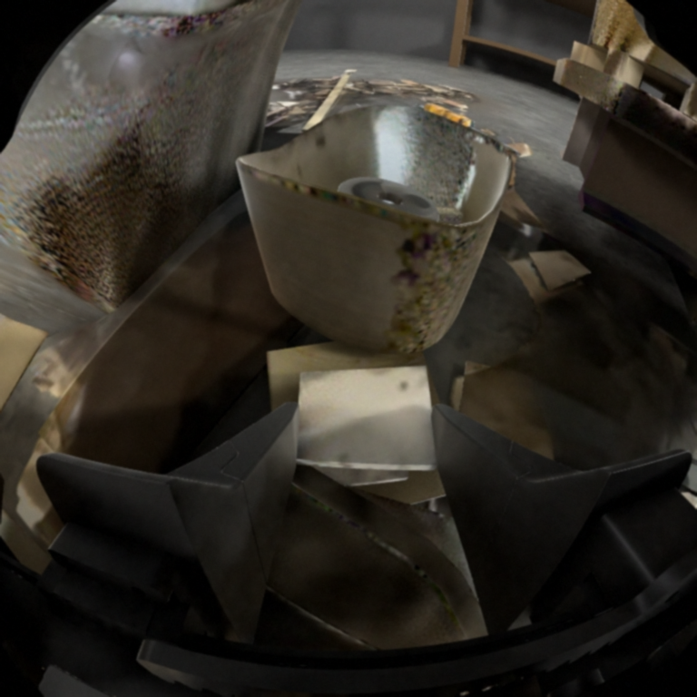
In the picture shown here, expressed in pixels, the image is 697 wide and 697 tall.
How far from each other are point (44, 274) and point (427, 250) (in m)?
0.157

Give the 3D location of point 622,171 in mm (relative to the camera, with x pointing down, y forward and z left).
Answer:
(-134, 169, -206)

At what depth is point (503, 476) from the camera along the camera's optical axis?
6.3cm

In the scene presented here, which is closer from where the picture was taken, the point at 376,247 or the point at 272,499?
the point at 272,499

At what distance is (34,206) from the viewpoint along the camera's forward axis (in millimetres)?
74

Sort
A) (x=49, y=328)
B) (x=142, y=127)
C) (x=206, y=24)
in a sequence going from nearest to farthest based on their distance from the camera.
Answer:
(x=206, y=24)
(x=142, y=127)
(x=49, y=328)

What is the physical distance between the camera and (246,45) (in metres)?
0.115

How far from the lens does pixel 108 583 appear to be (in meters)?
0.033

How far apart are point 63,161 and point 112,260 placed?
7.2 centimetres

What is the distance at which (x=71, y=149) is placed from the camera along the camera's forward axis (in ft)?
0.240

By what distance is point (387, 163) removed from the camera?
188mm

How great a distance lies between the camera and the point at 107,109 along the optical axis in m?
0.074

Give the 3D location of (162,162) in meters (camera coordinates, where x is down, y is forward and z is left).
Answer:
(-0.087, 0.125, 0.087)

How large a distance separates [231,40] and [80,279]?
0.432 feet

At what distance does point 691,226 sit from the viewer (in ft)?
0.517

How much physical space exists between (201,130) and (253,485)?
0.550 ft

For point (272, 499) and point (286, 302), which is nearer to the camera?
point (272, 499)
